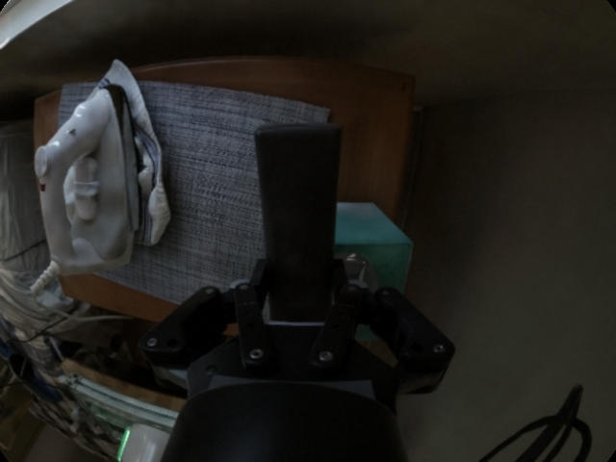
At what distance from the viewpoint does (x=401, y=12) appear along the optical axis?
218 millimetres

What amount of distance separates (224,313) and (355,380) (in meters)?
0.08

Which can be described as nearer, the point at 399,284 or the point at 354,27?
the point at 399,284

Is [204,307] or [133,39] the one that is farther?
[133,39]

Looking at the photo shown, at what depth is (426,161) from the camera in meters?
0.77

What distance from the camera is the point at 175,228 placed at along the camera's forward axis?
335 millimetres

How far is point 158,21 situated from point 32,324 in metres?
0.85

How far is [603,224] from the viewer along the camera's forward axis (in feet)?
0.61

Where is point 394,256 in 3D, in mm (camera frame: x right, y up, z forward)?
(71, -21, 208)

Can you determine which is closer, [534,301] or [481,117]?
[534,301]

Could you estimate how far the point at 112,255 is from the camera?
0.878ft

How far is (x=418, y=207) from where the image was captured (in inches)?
32.58

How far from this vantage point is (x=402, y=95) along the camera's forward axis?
278 millimetres

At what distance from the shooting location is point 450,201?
2.043ft

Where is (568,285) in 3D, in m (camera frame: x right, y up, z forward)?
(0.385, -0.080, 0.241)

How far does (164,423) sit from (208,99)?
0.52 metres
